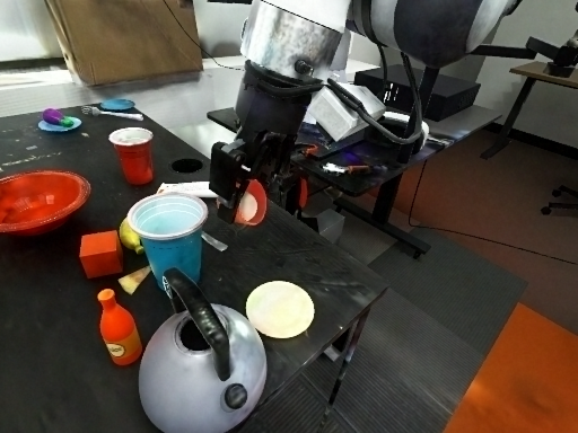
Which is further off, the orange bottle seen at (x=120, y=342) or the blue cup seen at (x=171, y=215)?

the blue cup

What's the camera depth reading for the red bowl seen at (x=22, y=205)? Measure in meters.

0.582 m

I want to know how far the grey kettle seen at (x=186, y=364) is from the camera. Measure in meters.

0.298 m

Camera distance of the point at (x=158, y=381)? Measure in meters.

0.301 m

